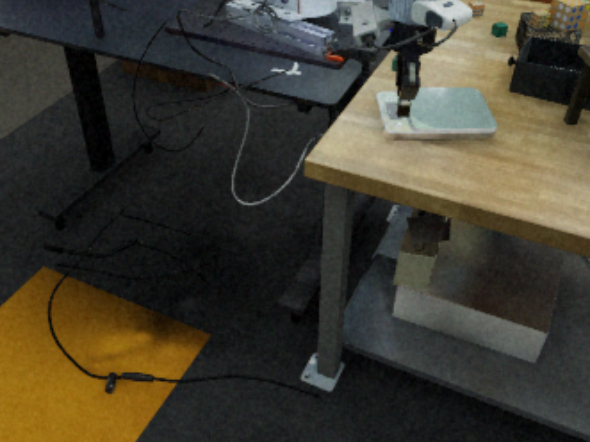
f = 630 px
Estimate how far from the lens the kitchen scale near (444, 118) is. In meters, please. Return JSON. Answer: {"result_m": 1.17}
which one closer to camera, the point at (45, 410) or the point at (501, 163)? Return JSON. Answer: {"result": "point at (501, 163)"}
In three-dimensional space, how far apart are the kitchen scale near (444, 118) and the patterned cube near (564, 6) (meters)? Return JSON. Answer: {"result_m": 0.43}
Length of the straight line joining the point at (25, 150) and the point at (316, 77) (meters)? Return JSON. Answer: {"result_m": 1.50}
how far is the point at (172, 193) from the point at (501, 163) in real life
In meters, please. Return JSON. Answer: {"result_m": 1.34}
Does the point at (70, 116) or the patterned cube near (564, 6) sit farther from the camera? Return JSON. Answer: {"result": "point at (70, 116)"}
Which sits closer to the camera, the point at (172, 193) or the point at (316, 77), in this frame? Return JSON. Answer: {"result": "point at (316, 77)"}
